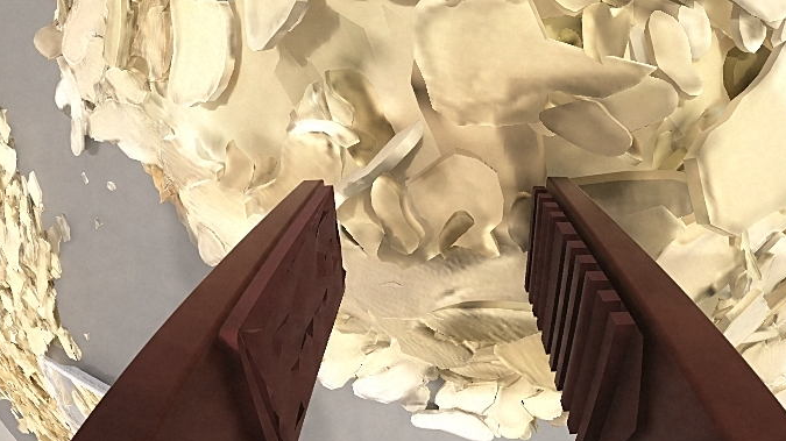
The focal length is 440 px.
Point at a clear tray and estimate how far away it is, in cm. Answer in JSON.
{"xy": [73, 419], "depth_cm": 33.2}
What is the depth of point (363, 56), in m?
0.081
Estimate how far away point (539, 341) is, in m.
0.104
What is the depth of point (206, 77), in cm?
8.4
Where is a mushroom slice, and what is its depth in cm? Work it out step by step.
Position in the image: (440, 189)
Edge pixels: (378, 216), (502, 198)
Size in pixels = √((502 − 378)² + (216 − 198)²) = 125 px
Actual size ≈ 2.4 cm
Distance = focal length × actual size / size in pixels = 440 × 2.4 / 125 = 8.4 cm
